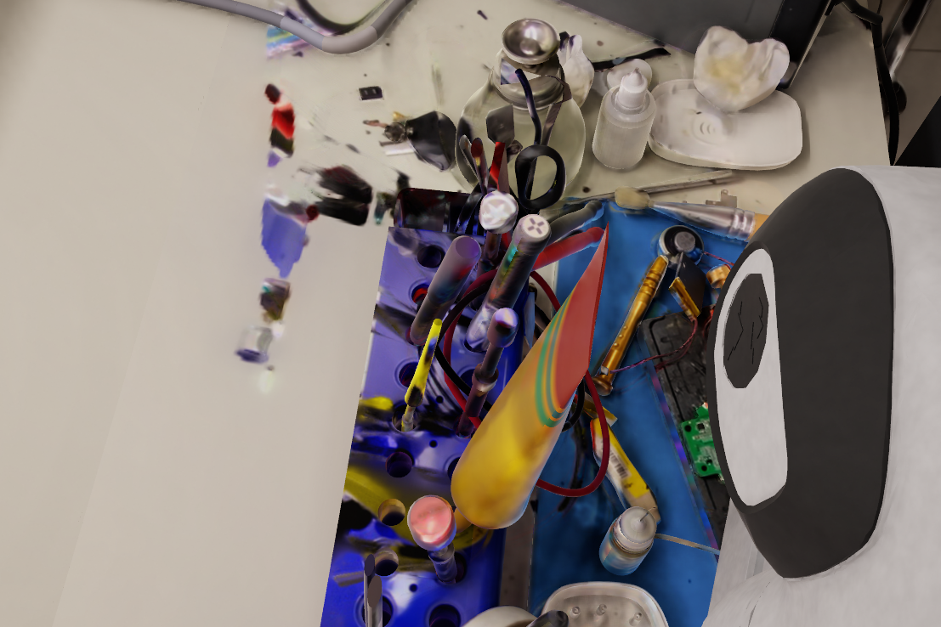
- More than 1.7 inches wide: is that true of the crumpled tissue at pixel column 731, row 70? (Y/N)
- Y
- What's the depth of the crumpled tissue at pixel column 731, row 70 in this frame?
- About 25.6 inches
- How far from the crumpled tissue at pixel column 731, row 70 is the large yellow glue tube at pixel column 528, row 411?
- About 15.4 inches
